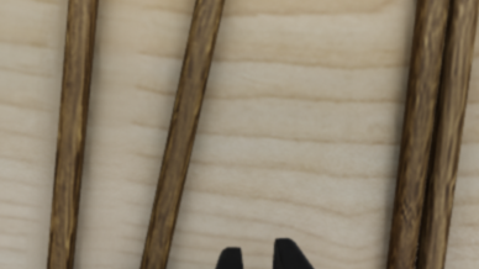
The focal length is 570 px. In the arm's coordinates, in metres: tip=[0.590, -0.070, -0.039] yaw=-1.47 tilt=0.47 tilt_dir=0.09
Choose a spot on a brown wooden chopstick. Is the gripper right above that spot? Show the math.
Brown wooden chopstick: at (451, 94)
Spot straight below the gripper: (241, 203)
Gap right in the picture ≈ 0.051 m
Gap up in the picture ≈ 0.029 m
Picture right, in the arm's axes = (cos(yaw), sin(yaw)) = (cos(-1.47), sin(-1.47)) = (0.101, -0.995)
Picture up, in the arm's axes = (-sin(yaw), cos(yaw)) = (0.995, 0.101)
Move = gap right · picture right + gap up · picture up = 0.051 · (0.101, -0.995) + 0.029 · (0.995, 0.101) = (0.034, -0.048) m
New position = tip + move = (0.590, -0.070) + (0.034, -0.048) = (0.624, -0.118) m
Distance to move = √(0.034² + (-0.048)²) = 0.059 m
Lined up (within 0.02 m)? 0.059 ≥ 0.02, so no
